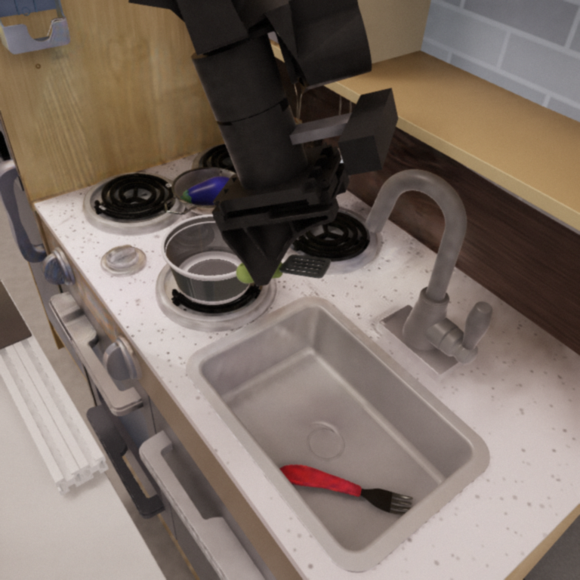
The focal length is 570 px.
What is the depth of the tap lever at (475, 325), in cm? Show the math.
Real span ≈ 2.1 cm
Opposite edges: (466, 320), (487, 331)
Apparent span = sqrt((487 - 466)^2 + (331 - 320)^2) = 24 px
Distance from the camera = focal length * real span / apparent span = 570 * 2.1 / 24 = 49.9 cm
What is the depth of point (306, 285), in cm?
67.9
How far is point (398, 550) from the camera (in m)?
0.457
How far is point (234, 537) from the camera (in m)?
0.589
